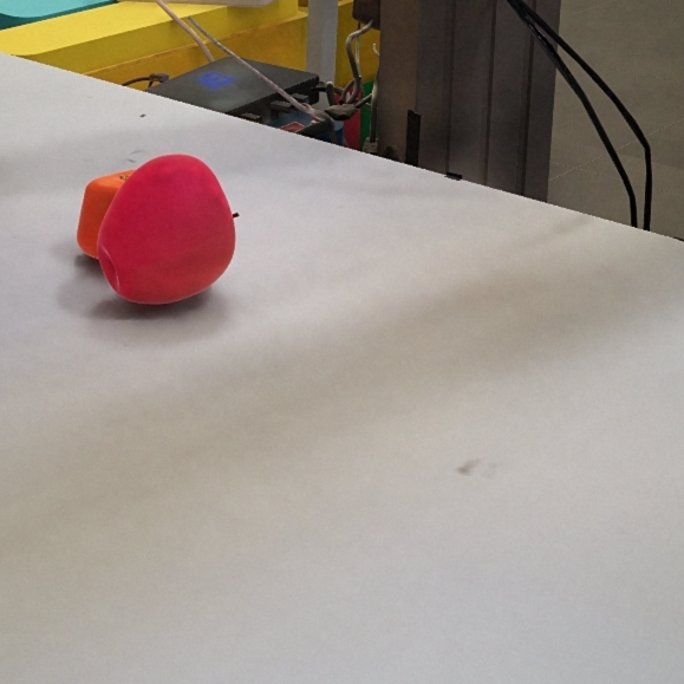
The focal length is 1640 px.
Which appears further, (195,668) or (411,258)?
(411,258)

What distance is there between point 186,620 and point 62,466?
142mm

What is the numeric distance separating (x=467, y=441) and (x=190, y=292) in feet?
0.681

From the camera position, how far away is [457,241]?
3.391 ft

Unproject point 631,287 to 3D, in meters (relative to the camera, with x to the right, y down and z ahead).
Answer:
(0.172, -0.032, 0.970)

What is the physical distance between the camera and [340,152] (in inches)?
46.78

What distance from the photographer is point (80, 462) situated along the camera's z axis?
772 mm

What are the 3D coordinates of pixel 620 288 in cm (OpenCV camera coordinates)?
(16.6, -3.2, 96.9)

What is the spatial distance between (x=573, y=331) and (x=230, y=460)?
236 millimetres

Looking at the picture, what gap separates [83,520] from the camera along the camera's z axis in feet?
2.380

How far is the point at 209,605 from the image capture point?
26.27 inches

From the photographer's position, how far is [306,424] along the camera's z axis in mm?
809

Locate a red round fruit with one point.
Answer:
(158, 236)

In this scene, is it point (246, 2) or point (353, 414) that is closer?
point (353, 414)

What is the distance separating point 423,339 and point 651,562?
0.785ft

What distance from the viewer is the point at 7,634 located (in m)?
0.647

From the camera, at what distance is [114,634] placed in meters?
0.648

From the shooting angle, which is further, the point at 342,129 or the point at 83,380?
the point at 342,129
